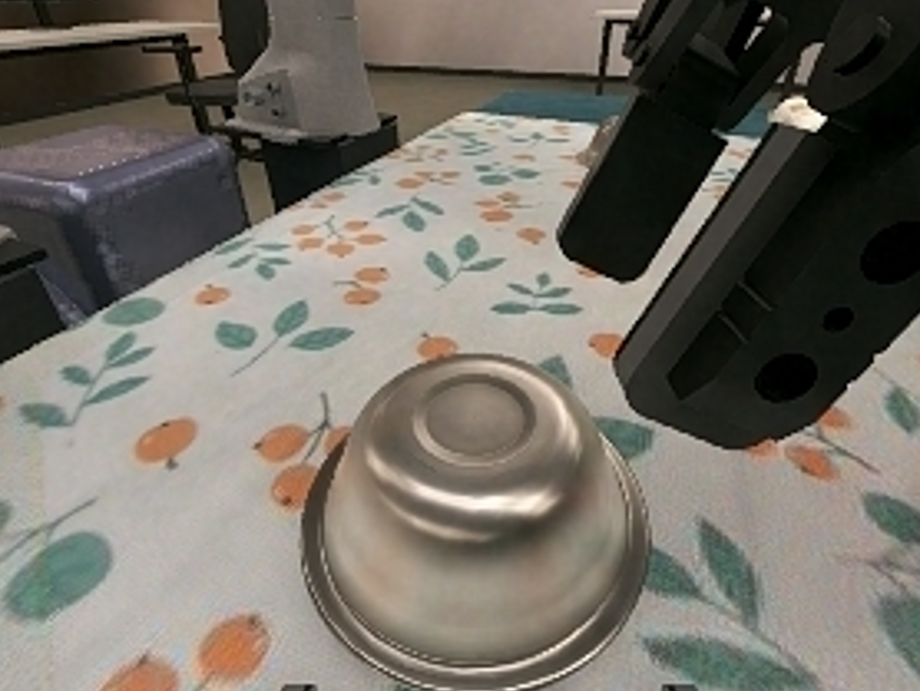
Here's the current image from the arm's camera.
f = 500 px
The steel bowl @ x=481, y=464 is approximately 10.5cm in width.
